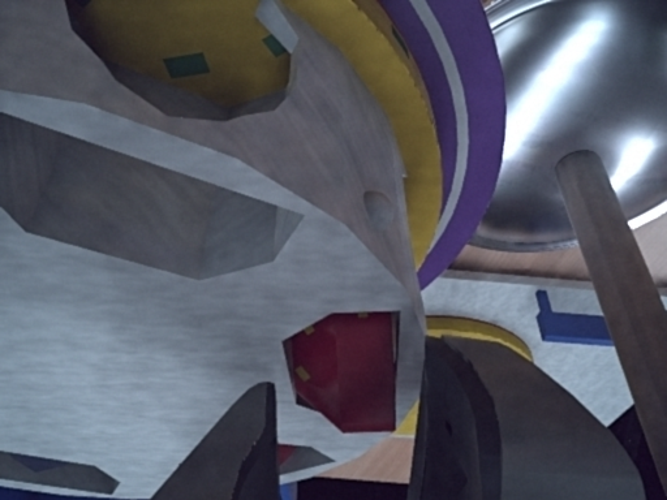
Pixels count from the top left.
1. How far is the spot at pixel (206, 461) from me, looking through this camera?
0.093 m
2. Find the depth of the spot at pixel (35, 188).
0.090 m
3. Tell which is farther away: the spot at pixel (633, 343) or the spot at pixel (85, 281).
The spot at pixel (633, 343)
